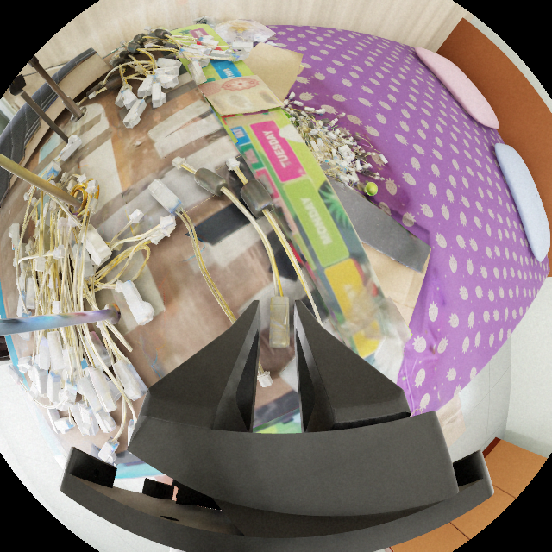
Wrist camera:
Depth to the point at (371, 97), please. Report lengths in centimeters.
Approximately 51.8 centimeters

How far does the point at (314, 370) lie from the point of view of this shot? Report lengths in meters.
Approximately 0.060 meters

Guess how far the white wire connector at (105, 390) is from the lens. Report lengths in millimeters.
Approximately 99 millimeters

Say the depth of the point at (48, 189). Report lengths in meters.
Approximately 0.085 meters

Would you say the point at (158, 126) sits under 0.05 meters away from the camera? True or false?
False

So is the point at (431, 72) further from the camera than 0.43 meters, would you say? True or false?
True

